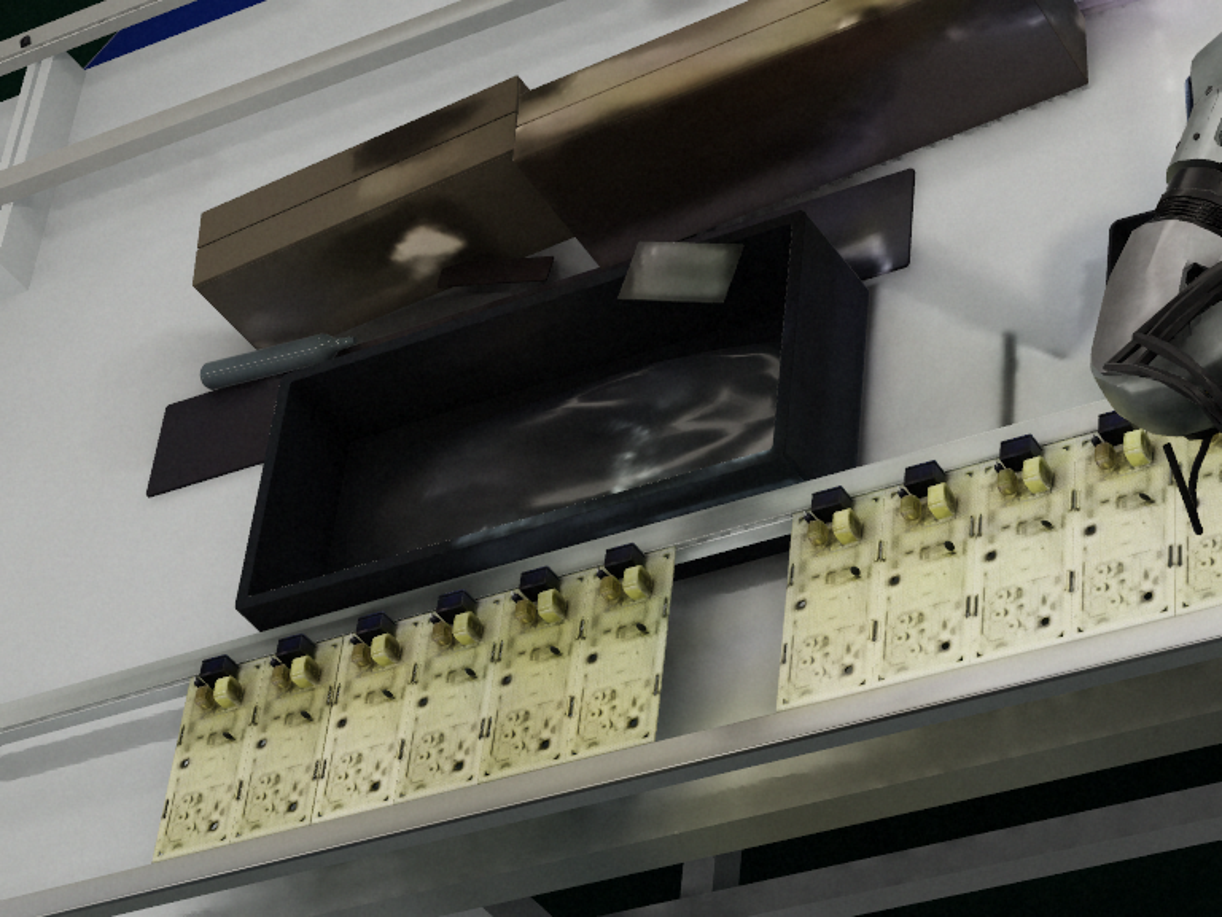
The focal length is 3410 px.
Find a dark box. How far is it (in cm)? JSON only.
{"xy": [818, 405], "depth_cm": 221.1}
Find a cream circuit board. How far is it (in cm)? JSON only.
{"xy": [556, 642], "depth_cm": 220.2}
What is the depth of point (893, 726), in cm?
202.2
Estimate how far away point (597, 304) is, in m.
2.361
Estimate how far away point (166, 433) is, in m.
2.654
